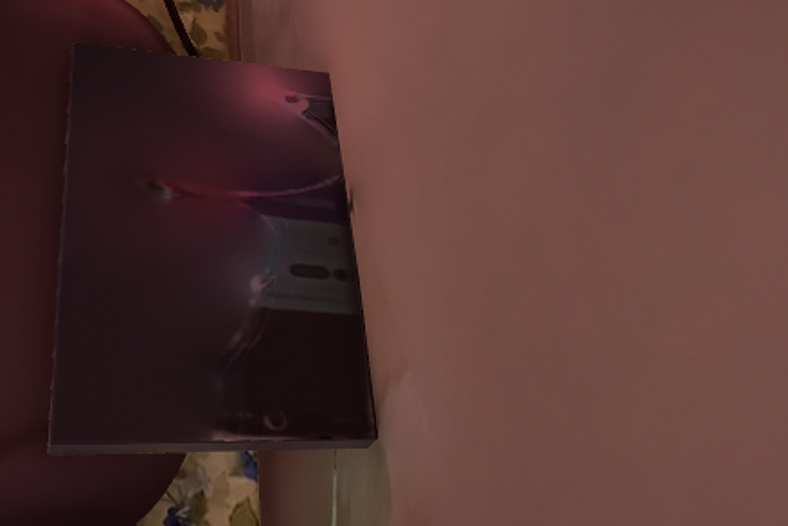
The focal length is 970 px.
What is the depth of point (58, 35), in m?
0.412
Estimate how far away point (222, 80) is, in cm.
41.2
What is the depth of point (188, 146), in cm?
38.9
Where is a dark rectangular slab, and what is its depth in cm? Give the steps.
Position in the image: (236, 251)
Edges: (59, 249), (354, 249)
Apparent size = 354 − 59 = 295 px
Physical size ≈ 11.1 cm
Distance from the camera = focal length × physical size ÷ apparent size = 970 × 11.1 ÷ 295 = 36.5 cm
